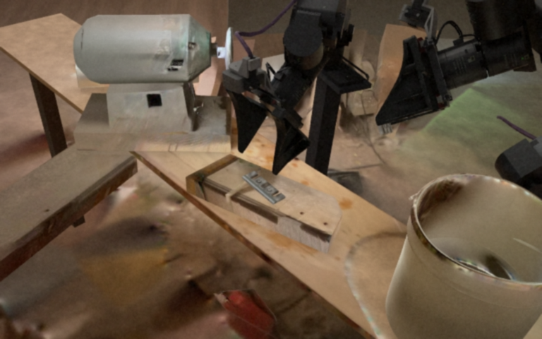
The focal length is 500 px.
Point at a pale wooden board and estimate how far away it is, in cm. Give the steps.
Pixel: (306, 212)
Opposite edges: (200, 169), (339, 229)
Apparent size = sqrt((339 - 200)^2 + (229 - 169)^2) = 151 px
Actual size ≈ 27.1 cm
Depth = focal length * actual size / apparent size = 500 * 27.1 / 151 = 89.7 cm
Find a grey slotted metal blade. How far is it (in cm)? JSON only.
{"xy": [265, 186], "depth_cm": 85.8}
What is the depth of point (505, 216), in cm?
68.9
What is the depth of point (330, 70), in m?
1.276
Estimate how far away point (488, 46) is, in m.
0.652
